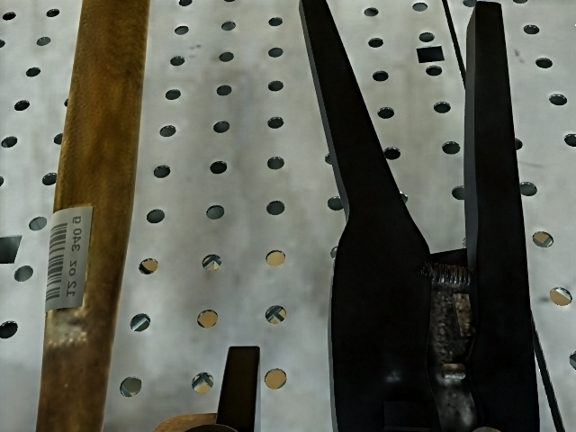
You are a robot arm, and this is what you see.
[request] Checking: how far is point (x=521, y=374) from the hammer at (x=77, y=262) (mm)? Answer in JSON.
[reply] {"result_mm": 132}
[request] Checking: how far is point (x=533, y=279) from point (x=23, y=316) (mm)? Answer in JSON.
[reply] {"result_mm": 190}
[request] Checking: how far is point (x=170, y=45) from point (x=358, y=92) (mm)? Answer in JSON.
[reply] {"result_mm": 152}
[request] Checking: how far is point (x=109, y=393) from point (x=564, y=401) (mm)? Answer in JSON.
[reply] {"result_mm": 151}
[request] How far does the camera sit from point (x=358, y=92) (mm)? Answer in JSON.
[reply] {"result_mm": 235}
